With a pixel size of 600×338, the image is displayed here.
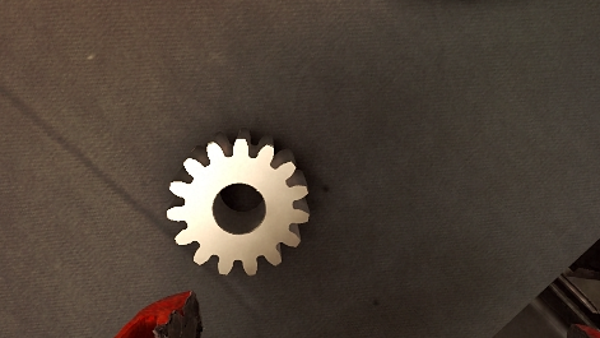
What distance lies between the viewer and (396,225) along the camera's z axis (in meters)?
0.193

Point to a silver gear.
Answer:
(231, 239)

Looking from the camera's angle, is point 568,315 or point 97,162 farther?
point 568,315

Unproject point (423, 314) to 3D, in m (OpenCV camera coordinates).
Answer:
(0.046, 0.054, 0.200)

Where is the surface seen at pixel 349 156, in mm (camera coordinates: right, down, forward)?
(17, -4, 187)

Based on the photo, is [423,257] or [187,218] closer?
[187,218]

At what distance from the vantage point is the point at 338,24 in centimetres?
17.8

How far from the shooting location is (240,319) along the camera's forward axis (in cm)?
19.6

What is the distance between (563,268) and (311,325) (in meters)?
0.096

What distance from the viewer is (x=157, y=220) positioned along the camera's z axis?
0.613 feet

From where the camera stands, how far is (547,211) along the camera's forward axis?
0.641ft

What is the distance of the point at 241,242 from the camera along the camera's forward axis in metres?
0.164

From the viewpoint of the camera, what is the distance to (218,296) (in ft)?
0.634

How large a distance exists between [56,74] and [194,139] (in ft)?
0.155

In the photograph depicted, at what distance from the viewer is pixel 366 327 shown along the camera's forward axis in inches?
7.85

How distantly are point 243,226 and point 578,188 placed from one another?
0.122 m

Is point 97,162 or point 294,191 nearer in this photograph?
point 294,191

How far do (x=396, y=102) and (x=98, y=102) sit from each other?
0.098 metres
